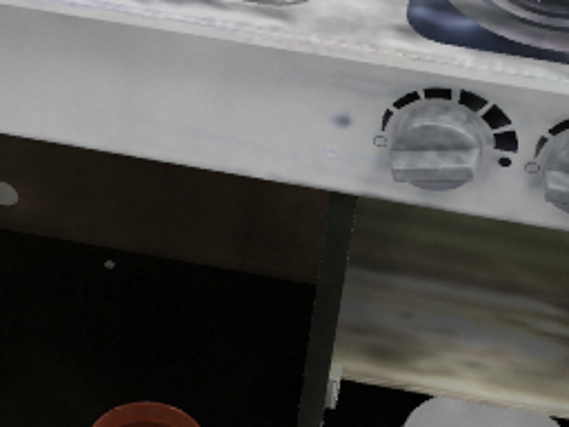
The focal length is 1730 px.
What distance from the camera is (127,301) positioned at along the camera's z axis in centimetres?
123.8

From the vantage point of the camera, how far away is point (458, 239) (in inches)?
41.57

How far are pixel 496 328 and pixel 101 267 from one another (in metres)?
0.364

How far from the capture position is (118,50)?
0.798m

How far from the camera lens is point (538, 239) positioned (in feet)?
3.485

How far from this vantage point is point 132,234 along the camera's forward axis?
49.65 inches

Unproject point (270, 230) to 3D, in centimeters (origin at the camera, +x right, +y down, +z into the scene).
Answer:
(-1.0, 1.2, 123.4)

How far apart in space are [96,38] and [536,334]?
34.5cm

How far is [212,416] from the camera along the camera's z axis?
1.167 metres

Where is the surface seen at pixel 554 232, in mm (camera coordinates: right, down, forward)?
(165, 12, 1068)

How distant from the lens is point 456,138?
783mm

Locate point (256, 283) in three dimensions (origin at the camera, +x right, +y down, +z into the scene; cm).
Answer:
(-2.0, 5.1, 126.0)

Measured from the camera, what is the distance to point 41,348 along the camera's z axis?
119.9cm

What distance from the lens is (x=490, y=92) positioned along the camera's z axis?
778 millimetres
